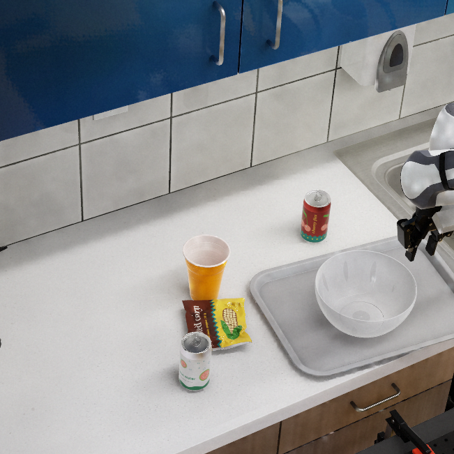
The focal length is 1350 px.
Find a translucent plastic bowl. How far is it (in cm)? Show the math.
Position in the image: (379, 294)
Edges: (316, 293), (416, 293)
Size in pixels = 416 - 316 = 100 px
True size ~ 20.4 cm
Depth = focal length * true size / size in pixels = 1350 * 20.4 / 100 = 275.4 cm
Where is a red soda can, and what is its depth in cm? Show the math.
Position in the image: (321, 206)
Edges: (312, 243), (318, 189)
Size in pixels = sqrt((318 - 312)**2 + (243 - 189)**2) = 54 px
True size ~ 11.3 cm
Depth = focal length * true size / size in pixels = 1350 * 11.3 / 54 = 282.5 cm
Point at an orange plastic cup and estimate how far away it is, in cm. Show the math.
Position in the image: (202, 249)
Edges: (206, 234), (206, 299)
Size in pixels = 299 - 234 = 65 px
True size ~ 12.8 cm
Depth = focal length * true size / size in pixels = 1350 * 12.8 / 65 = 265.8 cm
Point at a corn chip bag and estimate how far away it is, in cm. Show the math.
Position in the image: (220, 313)
Edges: (187, 327), (245, 317)
Size in pixels = sqrt((245 - 187)**2 + (327 - 317)**2) = 59 px
True size ~ 11.5 cm
Depth = focal length * true size / size in pixels = 1350 * 11.5 / 59 = 263.1 cm
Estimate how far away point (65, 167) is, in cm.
265.7
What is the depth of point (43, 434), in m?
2.365
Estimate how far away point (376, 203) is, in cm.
292.9
